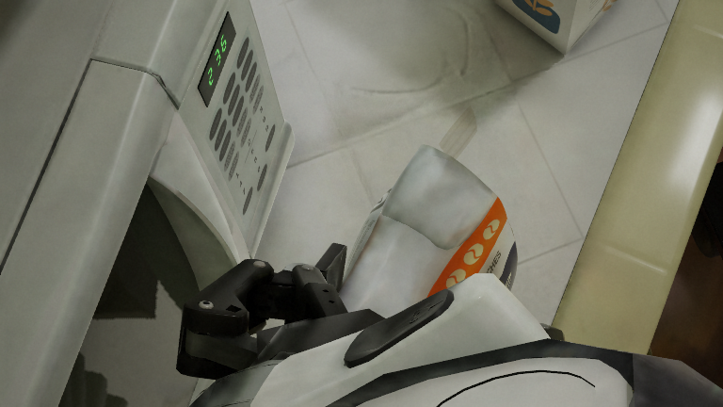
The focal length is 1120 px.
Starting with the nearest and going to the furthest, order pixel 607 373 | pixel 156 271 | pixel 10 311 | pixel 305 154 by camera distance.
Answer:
pixel 607 373, pixel 10 311, pixel 156 271, pixel 305 154

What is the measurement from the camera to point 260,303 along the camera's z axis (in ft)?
1.462

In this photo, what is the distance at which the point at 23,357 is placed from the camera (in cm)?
38.5

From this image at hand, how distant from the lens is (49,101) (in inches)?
16.42

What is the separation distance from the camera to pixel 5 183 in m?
0.406

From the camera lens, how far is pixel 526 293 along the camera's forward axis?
2.133ft

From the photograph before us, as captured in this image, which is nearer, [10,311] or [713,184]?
[10,311]

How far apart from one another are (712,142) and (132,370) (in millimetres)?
380

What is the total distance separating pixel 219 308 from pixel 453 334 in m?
0.149

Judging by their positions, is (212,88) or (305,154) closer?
(212,88)

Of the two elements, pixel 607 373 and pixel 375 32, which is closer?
pixel 607 373

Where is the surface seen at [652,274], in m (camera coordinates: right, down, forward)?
(0.168, 0.041, 0.647)

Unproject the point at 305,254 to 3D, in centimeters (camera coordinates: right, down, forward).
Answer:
(-3.3, 3.0, 66.7)

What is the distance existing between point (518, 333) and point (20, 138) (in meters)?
0.220

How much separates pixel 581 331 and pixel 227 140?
0.239 m

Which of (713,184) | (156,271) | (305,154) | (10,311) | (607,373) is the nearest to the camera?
(607,373)

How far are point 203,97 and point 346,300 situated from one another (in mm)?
106

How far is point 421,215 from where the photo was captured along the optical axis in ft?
1.641

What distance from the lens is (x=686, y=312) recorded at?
1.568m

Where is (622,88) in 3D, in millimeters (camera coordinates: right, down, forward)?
(161, -71, 692)

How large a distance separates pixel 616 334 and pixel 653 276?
4.2cm

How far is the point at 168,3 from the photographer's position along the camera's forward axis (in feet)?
1.408

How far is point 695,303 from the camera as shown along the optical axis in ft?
5.156
